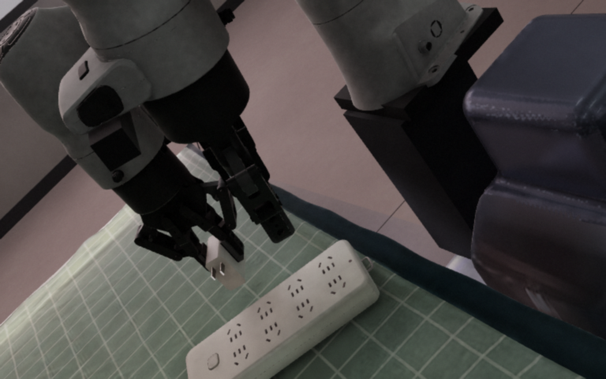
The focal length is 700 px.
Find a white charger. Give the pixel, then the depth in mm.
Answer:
(215, 258), 795 mm

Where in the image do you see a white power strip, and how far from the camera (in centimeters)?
(308, 303), 72.4 centimeters

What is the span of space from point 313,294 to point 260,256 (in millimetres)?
185

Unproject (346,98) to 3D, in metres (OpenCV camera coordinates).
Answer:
(0.064, -0.134, 1.025)

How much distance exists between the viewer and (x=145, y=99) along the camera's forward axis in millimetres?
477

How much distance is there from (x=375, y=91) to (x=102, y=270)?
0.55m

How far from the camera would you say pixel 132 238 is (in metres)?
1.17

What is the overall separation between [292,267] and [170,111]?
38.8 cm

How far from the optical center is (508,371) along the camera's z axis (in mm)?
565

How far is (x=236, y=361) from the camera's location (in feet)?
2.38

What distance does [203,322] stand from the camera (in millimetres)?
869

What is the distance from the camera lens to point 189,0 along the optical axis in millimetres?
460

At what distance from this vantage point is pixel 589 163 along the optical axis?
0.75 m

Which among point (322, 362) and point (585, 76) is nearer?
point (322, 362)

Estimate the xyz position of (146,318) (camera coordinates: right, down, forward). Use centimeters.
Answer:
(-21.5, 17.7, 95.7)

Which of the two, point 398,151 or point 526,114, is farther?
point 398,151

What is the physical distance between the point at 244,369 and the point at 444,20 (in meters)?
0.54

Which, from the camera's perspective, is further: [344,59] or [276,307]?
[344,59]

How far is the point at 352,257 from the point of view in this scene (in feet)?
2.42
